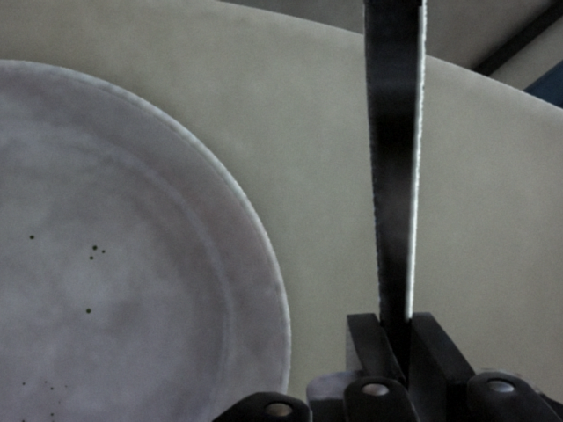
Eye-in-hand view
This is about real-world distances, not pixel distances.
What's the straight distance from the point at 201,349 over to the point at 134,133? approx 85 mm
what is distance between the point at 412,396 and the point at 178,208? They're about 116 mm apart.
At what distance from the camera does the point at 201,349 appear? Looks like 251 mm.
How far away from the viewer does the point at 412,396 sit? I'd estimate 159 mm.
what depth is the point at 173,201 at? Depth: 241 mm.
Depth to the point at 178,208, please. The depth is 241 mm.
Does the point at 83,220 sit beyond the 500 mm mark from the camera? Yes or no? no
